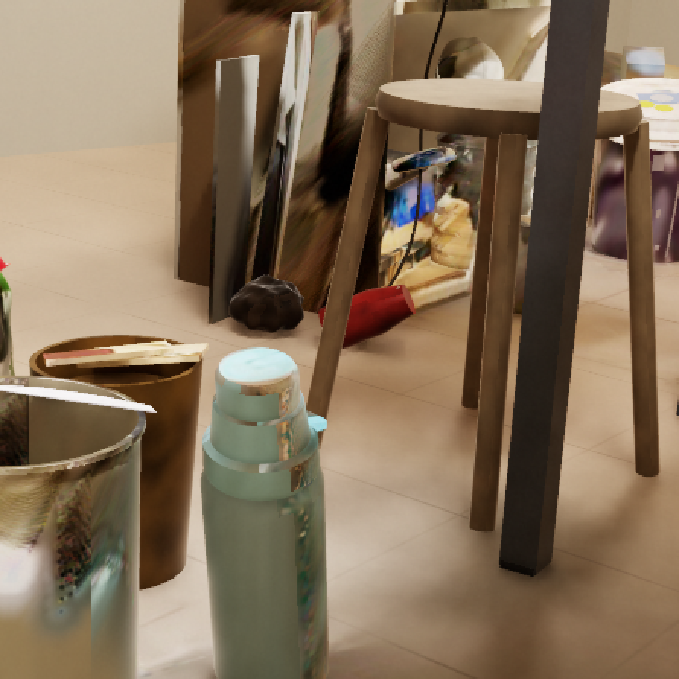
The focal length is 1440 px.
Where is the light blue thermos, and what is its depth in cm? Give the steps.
Position in the image: (277, 494)
Edges: (204, 529), (325, 528)
Span in the image = √((325 − 204)² + (529 − 528)²) = 121 px
Physical span ≈ 10.0 cm
Distance = focal length × physical span / span in the image = 1440 × 10.0 / 121 = 119.0 cm
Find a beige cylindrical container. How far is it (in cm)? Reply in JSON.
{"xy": [34, 475], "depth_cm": 111.4}
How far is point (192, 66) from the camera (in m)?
2.50
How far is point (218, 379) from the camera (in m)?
1.14
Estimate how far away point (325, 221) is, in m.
2.40
